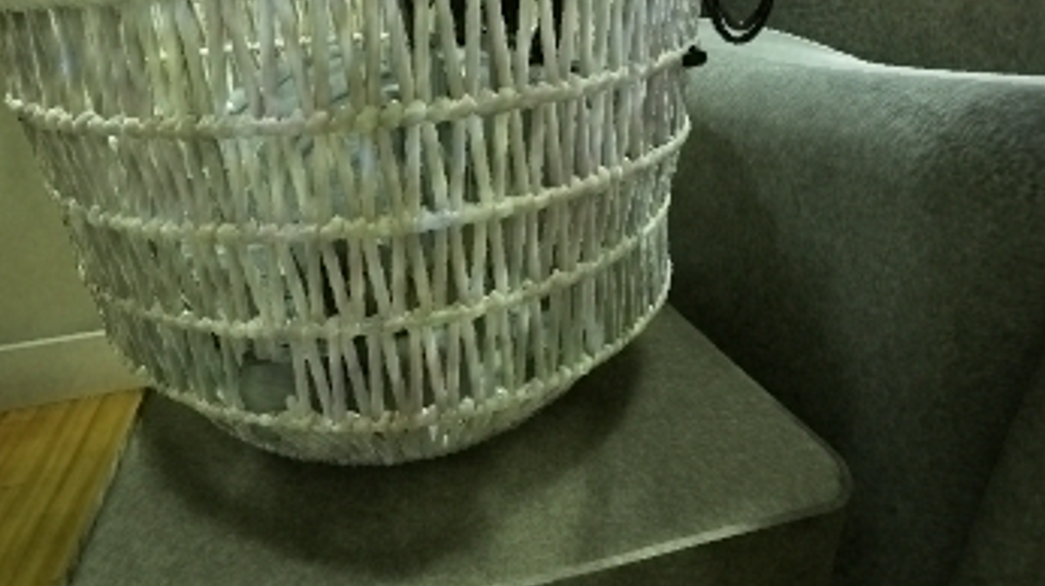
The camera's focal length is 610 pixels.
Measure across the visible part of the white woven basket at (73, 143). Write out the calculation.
Actual span ≈ 37.4 cm
Opposite edges: (69, 234), (673, 179)
Apparent span = √((673 − 69)² + (234 − 179)²) = 606 px
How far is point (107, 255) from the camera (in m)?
0.359
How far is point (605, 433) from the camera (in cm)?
46.0
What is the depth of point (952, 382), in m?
0.414
